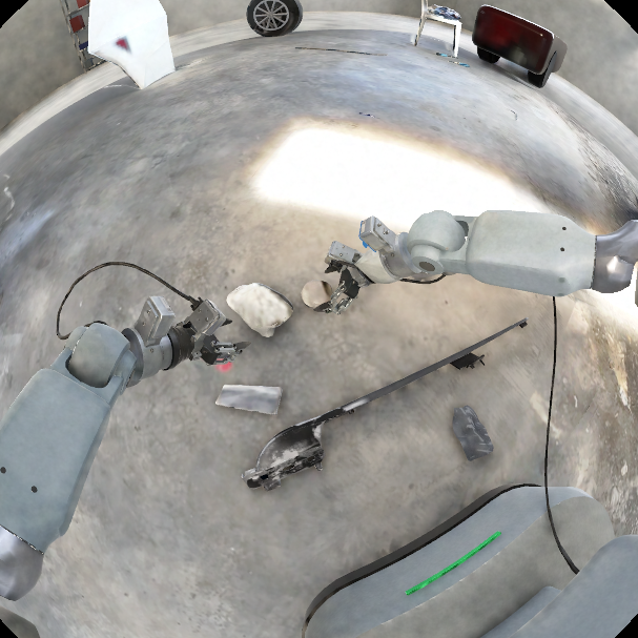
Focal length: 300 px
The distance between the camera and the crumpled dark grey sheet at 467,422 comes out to 56.6 centimeters.
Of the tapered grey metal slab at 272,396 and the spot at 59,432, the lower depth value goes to the spot at 59,432.
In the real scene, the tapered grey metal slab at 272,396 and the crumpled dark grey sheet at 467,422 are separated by 42.2 centimeters, point to point.
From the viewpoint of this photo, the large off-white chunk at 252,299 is 65.1 centimeters away.
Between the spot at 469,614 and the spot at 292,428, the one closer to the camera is the spot at 469,614.
